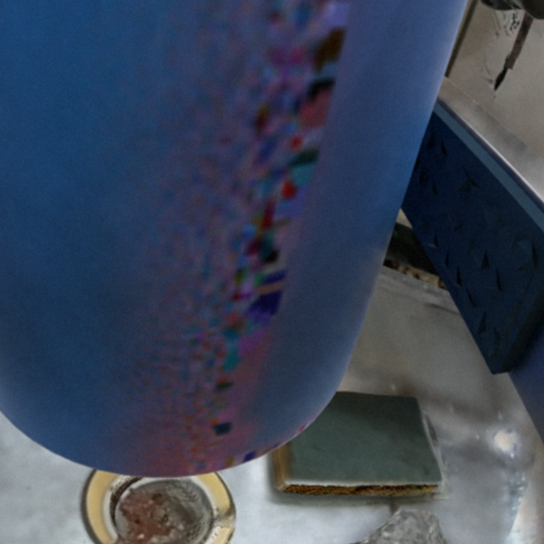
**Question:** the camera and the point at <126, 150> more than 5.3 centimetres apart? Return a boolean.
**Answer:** false

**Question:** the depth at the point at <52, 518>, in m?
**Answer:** 0.287 metres

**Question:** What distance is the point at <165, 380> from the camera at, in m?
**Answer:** 0.057 metres

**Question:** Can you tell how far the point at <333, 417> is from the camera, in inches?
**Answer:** 15.1 inches

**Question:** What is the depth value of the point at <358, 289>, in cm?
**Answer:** 6.5 centimetres

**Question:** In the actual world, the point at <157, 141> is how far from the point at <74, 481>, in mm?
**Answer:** 323 millimetres

